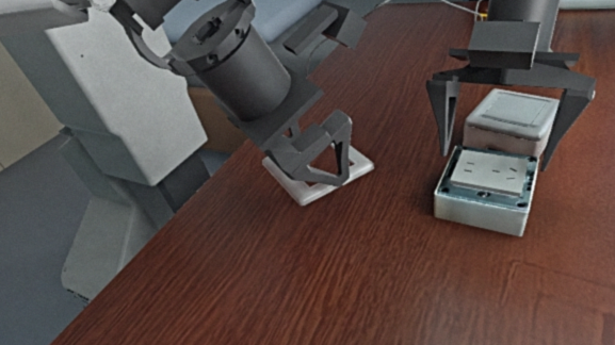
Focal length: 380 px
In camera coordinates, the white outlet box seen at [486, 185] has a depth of 36.5 centimeters.
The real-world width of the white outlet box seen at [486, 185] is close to 8.6 centimeters.
